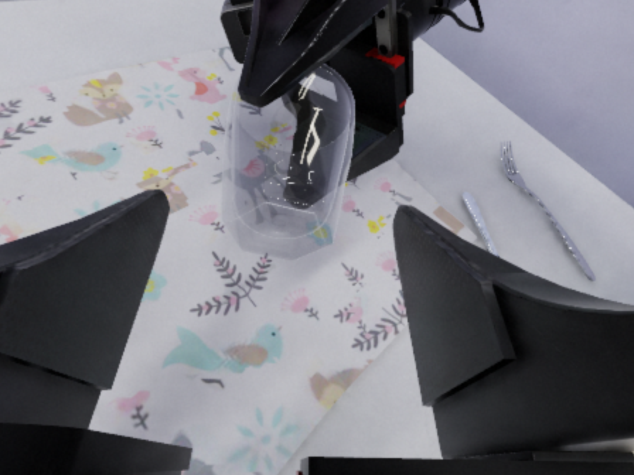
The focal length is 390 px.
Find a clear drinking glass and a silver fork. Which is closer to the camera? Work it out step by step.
Clear drinking glass: at (297, 160), depth ≈ 14.4 cm
Silver fork: at (589, 273), depth ≈ 43.0 cm
Comparison: 14.4 < 43.0
Closer to the camera: clear drinking glass
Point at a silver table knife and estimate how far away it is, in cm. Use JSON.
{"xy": [473, 211], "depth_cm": 42.3}
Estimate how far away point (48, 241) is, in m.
0.090
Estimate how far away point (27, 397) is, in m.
0.083
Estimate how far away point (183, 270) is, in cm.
27.9
